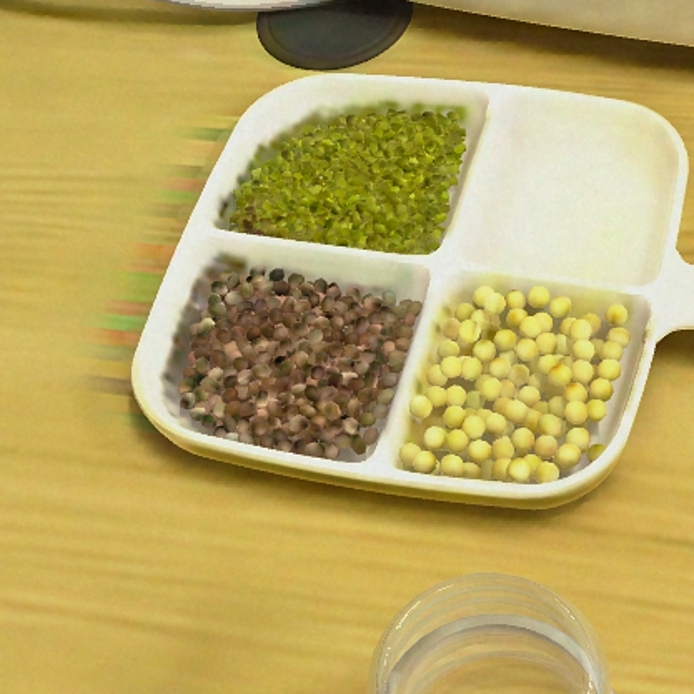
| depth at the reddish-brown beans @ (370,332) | 0.503 m. |
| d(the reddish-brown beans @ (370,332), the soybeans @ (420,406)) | 0.038 m. |
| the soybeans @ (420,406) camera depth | 0.476 m. |
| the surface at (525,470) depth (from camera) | 0.453 m. |
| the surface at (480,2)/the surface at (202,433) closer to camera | The surface at (202,433). |
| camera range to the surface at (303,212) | 0.532 m. |
